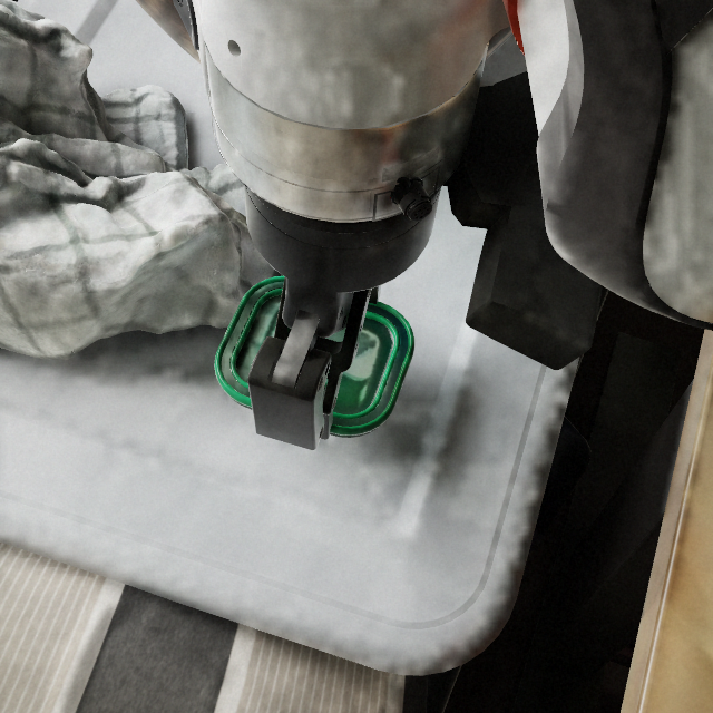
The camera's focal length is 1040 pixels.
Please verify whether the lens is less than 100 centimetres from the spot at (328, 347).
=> yes
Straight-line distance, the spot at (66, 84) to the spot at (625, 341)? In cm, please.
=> 75.9
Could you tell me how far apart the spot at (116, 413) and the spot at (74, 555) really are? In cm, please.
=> 7.8
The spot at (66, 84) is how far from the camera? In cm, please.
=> 55.9
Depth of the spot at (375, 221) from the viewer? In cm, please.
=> 34.5
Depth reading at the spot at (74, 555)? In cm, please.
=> 50.0
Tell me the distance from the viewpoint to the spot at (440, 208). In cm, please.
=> 61.0
